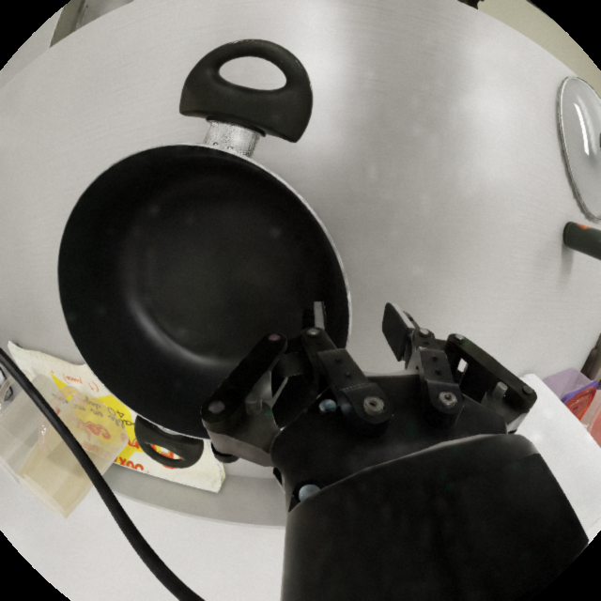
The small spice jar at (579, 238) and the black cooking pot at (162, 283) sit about 53.1 cm from each other.
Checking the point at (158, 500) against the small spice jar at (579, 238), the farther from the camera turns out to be the point at (158, 500).
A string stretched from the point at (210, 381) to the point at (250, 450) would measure 23.0 cm.
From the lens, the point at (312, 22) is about 15.3 cm away.
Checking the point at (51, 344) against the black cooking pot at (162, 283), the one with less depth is the black cooking pot at (162, 283).
